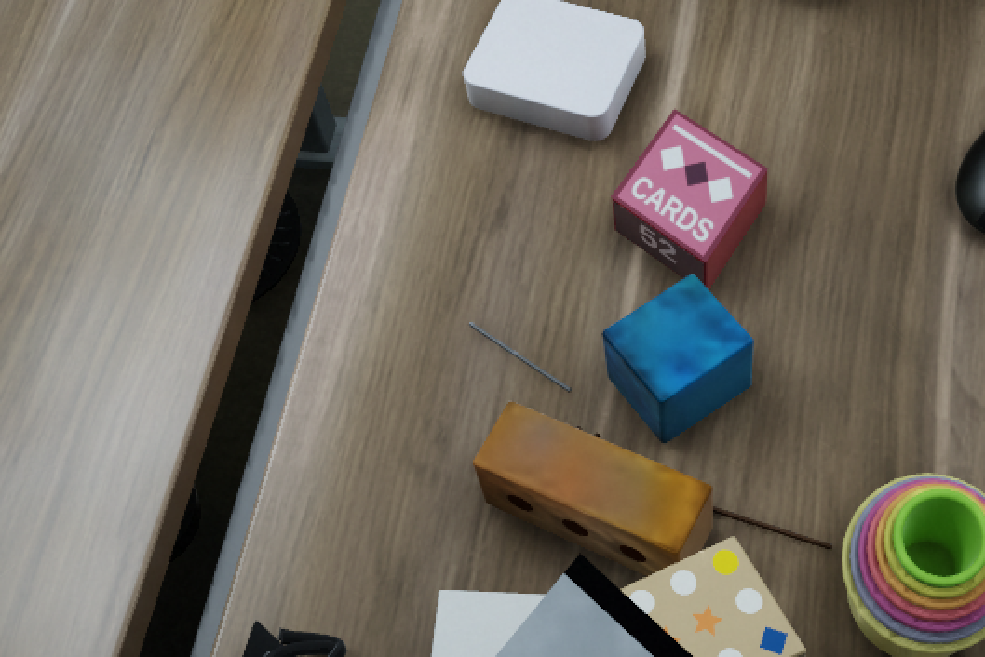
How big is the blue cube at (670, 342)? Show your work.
Actual span ≈ 6.7 cm
Endpoints: (644, 303), (714, 409)
Span in the image = √((714 − 644)² + (409 − 303)²) = 127 px
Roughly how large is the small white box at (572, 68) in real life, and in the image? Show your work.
Actual span ≈ 9.6 cm
Endpoints: (478, 42), (632, 86)
Span in the image = √((632 − 478)² + (86 − 42)²) = 160 px
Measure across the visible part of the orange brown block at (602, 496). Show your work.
Actual span ≈ 11.6 cm
Endpoints: (482, 443), (705, 542)
Span in the image = √((705 − 482)² + (542 − 443)²) = 244 px
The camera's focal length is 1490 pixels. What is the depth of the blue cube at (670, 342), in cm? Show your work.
Depth = focal length × actual span ÷ span in the image = 1490 × 6.7 ÷ 127 = 78.6 cm
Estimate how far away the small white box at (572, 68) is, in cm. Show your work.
Depth = focal length × actual span ÷ span in the image = 1490 × 9.6 ÷ 160 = 89.4 cm
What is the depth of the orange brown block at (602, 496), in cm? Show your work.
Depth = focal length × actual span ÷ span in the image = 1490 × 11.6 ÷ 244 = 70.8 cm
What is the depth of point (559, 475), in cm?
71.0
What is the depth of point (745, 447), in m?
0.76
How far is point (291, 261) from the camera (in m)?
1.85
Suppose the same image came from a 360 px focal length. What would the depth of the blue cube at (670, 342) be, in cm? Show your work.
Depth = focal length × actual span ÷ span in the image = 360 × 6.7 ÷ 127 = 19.0 cm
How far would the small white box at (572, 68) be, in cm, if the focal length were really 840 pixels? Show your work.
Depth = focal length × actual span ÷ span in the image = 840 × 9.6 ÷ 160 = 50.4 cm
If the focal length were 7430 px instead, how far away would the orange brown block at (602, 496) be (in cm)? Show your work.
Depth = focal length × actual span ÷ span in the image = 7430 × 11.6 ÷ 244 = 353.2 cm
